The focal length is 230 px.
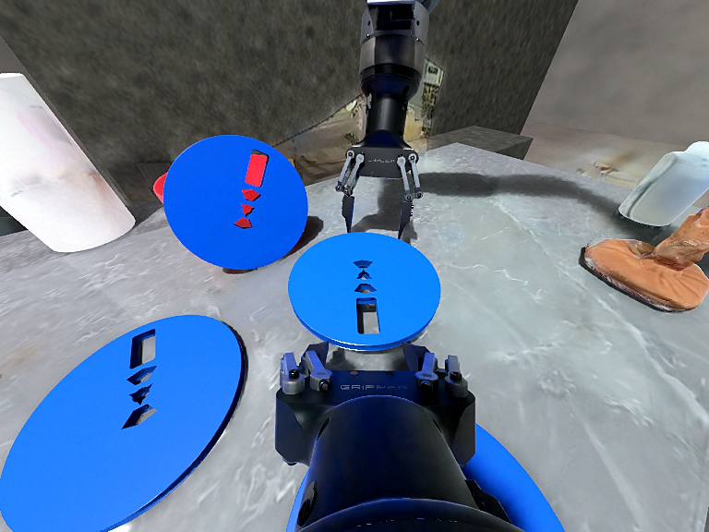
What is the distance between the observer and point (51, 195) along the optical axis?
0.335 meters

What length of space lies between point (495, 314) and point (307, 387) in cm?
26.8

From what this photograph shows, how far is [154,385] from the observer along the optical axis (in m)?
0.219

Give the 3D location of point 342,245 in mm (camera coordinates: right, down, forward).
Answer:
(-16, -29, 313)

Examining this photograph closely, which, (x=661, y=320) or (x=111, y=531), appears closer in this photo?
(x=111, y=531)

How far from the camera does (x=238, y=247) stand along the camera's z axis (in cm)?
32.2

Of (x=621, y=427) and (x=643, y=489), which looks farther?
(x=621, y=427)

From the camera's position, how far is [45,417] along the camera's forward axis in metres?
0.201

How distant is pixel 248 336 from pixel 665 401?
1.396 ft

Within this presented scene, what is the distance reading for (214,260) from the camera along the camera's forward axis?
0.311 meters

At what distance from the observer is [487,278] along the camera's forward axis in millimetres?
334

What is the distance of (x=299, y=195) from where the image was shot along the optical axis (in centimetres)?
34.4

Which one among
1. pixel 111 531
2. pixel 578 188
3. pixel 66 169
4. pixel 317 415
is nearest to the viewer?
pixel 317 415

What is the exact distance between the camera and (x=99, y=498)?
16.4 cm

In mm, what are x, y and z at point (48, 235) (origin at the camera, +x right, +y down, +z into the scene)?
(-488, -48, 363)

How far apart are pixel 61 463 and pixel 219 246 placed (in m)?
0.228

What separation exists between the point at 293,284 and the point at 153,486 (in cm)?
18.6
